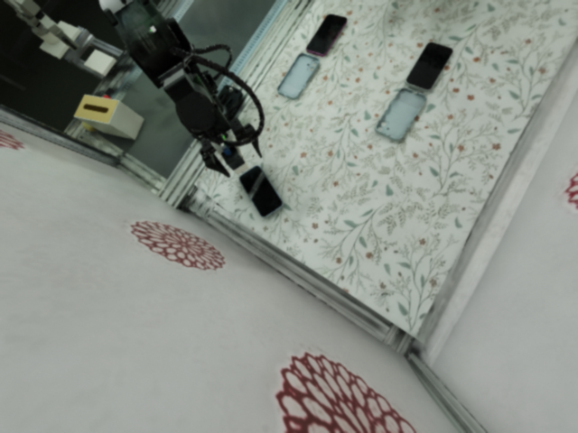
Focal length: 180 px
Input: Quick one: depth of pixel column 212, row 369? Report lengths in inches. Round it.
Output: 6
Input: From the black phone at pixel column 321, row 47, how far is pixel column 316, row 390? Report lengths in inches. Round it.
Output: 32
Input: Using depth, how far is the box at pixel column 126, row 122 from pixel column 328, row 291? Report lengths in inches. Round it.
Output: 32
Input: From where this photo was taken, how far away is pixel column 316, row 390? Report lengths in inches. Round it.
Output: 7
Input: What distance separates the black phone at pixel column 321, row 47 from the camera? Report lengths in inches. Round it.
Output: 22
